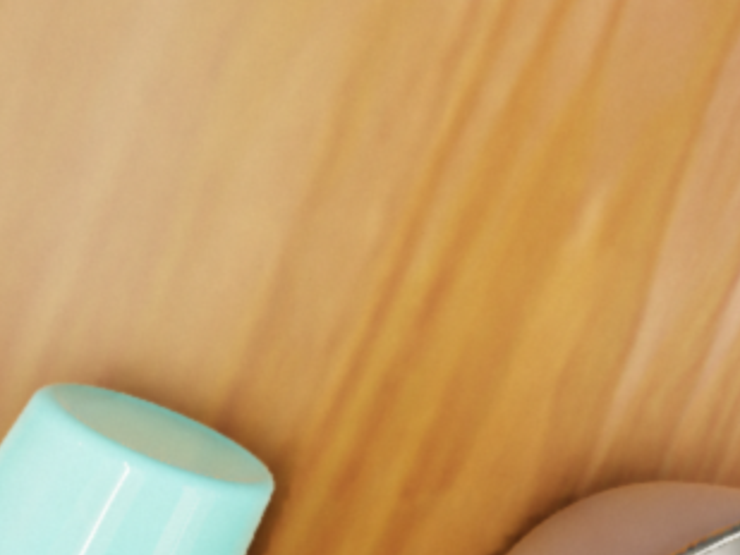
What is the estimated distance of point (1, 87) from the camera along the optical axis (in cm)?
10.9

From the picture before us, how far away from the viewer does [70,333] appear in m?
0.110

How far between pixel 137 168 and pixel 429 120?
5.6 cm

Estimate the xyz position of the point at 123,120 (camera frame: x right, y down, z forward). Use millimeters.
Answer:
(-42, -26, 112)

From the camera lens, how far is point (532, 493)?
0.127 metres

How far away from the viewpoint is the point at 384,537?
0.121 m

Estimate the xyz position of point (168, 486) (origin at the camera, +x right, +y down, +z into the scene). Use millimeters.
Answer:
(-26, 28, 76)

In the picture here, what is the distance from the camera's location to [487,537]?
125 millimetres

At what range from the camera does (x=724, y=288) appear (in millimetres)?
134

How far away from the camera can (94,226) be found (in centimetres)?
11.1

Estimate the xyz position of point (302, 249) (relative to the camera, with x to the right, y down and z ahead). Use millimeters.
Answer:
(-12, -4, 117)

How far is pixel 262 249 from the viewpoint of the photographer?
0.116 metres

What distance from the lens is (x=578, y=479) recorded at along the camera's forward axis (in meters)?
0.129

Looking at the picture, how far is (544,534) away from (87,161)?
0.112m
